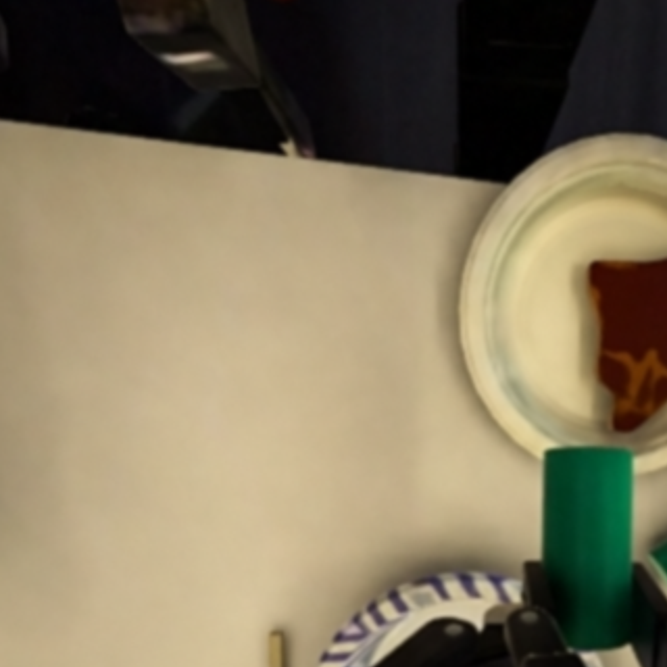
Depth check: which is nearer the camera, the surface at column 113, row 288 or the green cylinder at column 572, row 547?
The green cylinder at column 572, row 547
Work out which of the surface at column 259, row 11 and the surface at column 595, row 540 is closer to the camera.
The surface at column 595, row 540
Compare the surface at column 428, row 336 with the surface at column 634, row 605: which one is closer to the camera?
The surface at column 634, row 605
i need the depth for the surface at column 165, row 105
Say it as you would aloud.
One thousand one hundred five millimetres
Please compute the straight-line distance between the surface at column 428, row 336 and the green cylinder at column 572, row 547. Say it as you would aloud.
One hundred thirty-seven millimetres
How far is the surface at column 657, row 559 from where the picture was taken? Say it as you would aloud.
One hundred ninety-one millimetres
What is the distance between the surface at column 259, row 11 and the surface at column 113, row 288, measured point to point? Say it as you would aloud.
Nine hundred thirty millimetres
